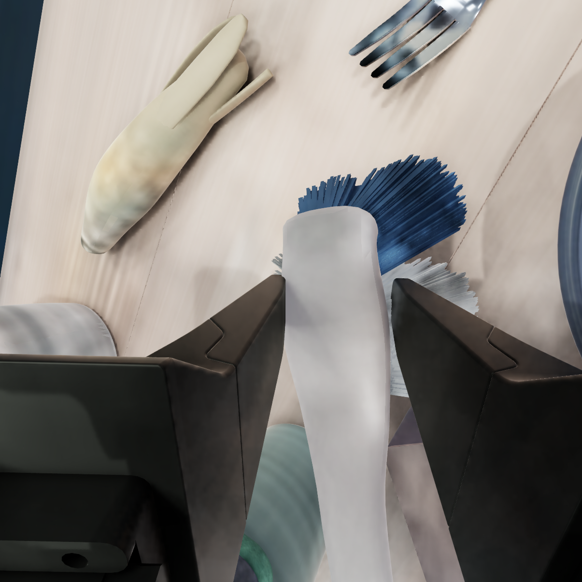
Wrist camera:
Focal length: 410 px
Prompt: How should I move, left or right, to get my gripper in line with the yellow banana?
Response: left

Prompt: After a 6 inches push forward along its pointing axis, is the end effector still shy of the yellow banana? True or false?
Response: false

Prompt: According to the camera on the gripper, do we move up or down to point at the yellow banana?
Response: up

